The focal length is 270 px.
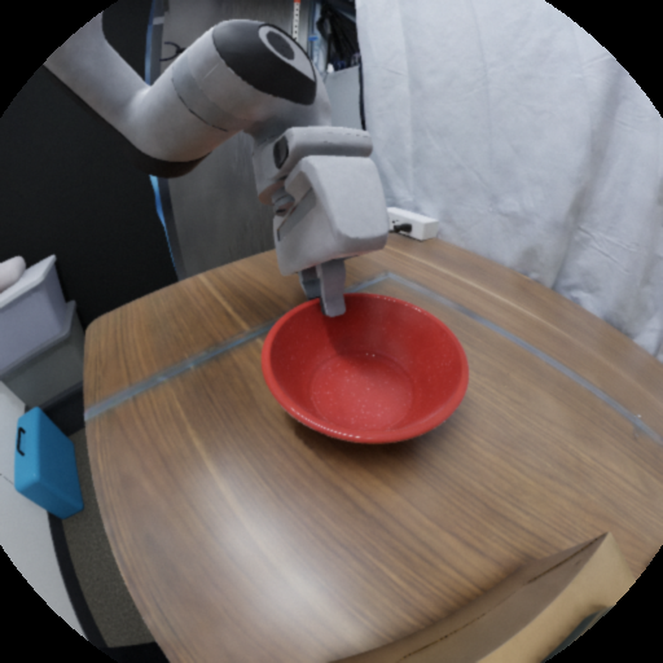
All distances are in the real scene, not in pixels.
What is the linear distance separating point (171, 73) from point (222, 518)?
12.75 inches

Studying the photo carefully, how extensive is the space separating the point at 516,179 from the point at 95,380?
0.758 metres

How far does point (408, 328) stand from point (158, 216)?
1.507m

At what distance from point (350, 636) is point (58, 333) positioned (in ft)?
4.589

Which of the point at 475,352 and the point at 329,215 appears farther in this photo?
the point at 475,352

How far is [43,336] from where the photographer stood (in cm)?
70.3

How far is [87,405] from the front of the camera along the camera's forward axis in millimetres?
200

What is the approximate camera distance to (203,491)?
15.9 cm

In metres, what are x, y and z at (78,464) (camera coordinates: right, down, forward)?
(-1.277, 0.670, 0.823)

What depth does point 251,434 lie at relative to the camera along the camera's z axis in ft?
0.661

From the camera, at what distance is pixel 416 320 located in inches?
9.80

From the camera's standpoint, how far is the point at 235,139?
1.250 metres

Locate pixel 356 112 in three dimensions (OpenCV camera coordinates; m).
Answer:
(0.156, -1.353, 1.287)

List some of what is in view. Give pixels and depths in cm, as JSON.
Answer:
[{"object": "red bowl", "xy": [408, 367], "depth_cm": 25.2}]

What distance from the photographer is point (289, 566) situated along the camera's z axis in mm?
123

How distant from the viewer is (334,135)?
0.500ft

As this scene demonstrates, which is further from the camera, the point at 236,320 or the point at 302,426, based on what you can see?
the point at 236,320
